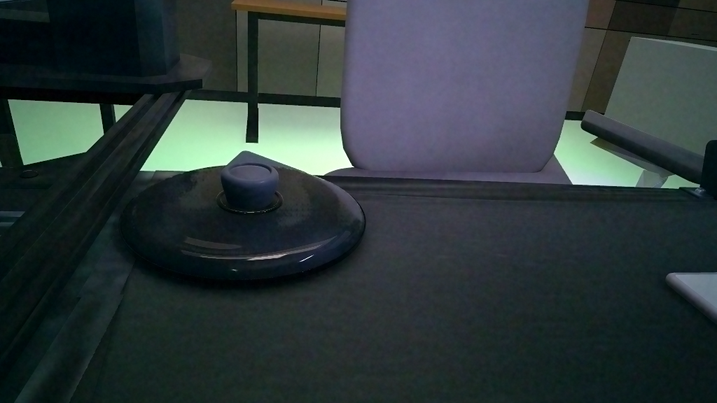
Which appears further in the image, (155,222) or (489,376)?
(155,222)

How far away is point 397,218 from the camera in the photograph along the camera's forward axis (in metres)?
0.245

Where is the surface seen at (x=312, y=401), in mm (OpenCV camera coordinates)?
(-14, 59, 133)

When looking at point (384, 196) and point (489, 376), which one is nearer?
point (489, 376)

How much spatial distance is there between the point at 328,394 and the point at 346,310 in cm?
4.0

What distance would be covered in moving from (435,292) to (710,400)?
0.321ft

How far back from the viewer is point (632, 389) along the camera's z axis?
0.151 meters

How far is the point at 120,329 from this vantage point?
0.494 ft

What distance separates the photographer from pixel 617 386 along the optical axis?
0.151m

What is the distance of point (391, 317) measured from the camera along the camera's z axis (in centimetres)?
17.0

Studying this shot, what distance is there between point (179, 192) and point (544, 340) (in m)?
0.176

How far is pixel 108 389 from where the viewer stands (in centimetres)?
12.9

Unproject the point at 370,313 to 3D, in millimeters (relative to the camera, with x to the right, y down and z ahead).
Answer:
(4, 43, 171)

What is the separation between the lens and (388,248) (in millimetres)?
216

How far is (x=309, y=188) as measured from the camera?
0.239 metres

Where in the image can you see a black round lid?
(227,203)

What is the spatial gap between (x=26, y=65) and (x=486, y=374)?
0.410 meters

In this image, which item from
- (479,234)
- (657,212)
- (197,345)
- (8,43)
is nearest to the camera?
(197,345)
